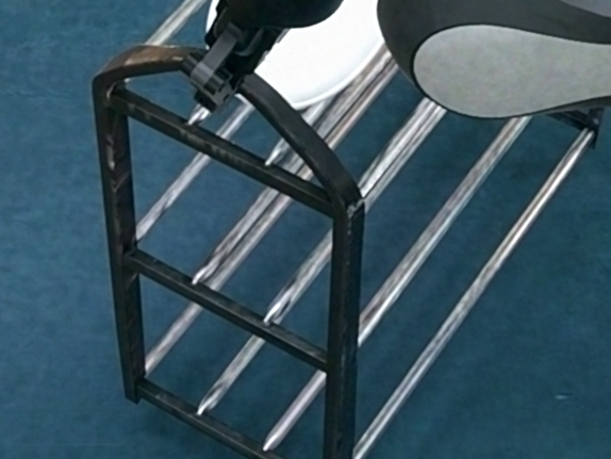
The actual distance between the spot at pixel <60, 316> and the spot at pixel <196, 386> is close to 0.13 metres.
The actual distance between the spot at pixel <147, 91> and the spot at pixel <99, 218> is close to 0.15 metres.
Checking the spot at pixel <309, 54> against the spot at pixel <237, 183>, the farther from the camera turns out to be the spot at pixel <237, 183>.
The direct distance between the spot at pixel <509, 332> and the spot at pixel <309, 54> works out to 0.44 metres.
